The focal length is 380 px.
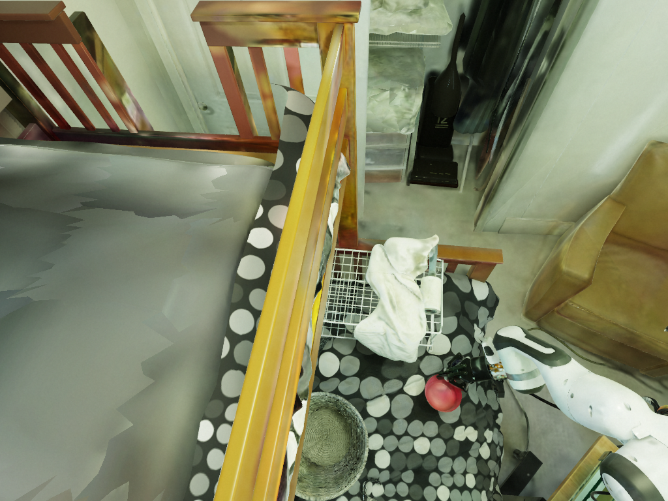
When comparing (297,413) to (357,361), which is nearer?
(297,413)

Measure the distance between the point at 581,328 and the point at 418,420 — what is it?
1.24 meters

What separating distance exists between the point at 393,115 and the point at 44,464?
84.08 inches

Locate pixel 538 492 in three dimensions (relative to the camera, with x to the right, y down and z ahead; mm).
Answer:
(995, 1176, 1829)

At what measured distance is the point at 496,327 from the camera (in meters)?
2.27

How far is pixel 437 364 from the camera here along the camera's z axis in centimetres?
139.3

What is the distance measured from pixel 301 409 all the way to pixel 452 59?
7.630 ft

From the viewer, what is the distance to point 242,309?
1.966ft

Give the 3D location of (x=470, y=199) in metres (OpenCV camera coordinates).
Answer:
(1.011, -0.379, 2.781)

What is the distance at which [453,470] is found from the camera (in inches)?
48.85

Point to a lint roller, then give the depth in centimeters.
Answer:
(426, 286), 113.8 centimeters

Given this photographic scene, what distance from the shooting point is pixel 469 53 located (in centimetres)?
206.6

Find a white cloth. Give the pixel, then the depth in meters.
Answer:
(383,338), 1.173 meters

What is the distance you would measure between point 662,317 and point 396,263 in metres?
1.60

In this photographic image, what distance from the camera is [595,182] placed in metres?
2.14

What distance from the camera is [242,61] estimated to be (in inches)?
70.14

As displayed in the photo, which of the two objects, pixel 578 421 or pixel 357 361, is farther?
pixel 357 361

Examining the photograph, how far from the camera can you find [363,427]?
1.08 meters

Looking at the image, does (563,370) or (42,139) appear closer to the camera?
(563,370)
